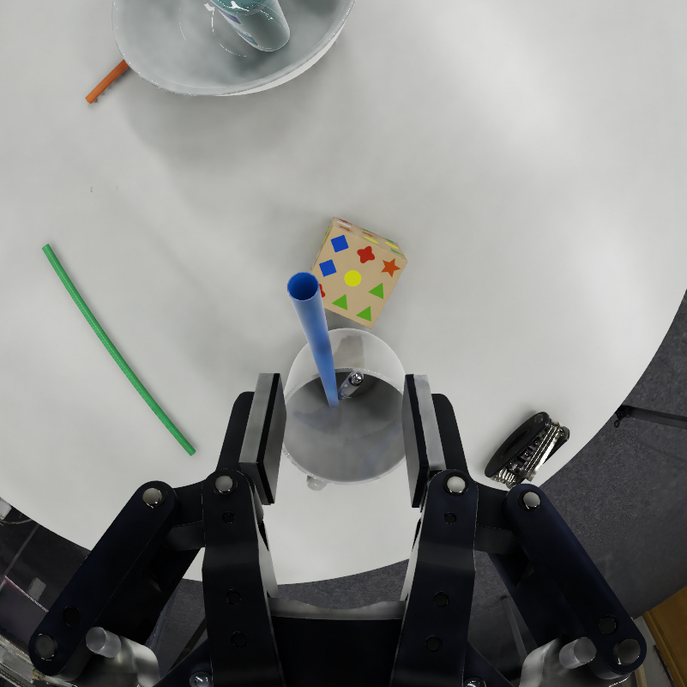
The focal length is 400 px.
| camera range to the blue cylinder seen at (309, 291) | 11 cm |
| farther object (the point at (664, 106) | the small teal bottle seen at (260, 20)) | the point at (664, 106) |
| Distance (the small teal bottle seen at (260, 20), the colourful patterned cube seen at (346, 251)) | 15 cm |
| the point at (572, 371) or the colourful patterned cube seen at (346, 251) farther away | the point at (572, 371) |
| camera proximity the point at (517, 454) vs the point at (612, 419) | the point at (517, 454) |
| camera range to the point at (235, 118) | 26 cm |
